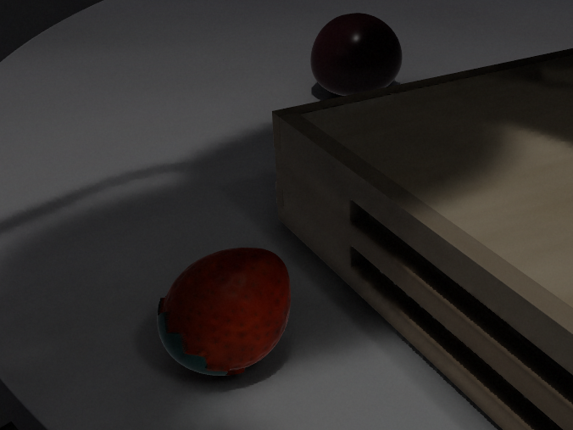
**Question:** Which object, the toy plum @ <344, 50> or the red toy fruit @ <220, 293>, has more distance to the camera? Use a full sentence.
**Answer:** Of the toy plum @ <344, 50> and the red toy fruit @ <220, 293>, the one with the larger depth is the toy plum.

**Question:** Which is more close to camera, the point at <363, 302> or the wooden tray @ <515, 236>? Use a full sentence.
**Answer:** For the point at <363, 302> versus the wooden tray @ <515, 236>, closer to the camera is the wooden tray @ <515, 236>.

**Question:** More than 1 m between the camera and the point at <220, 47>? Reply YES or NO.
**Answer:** NO

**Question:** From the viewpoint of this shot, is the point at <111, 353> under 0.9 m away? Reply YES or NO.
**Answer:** YES

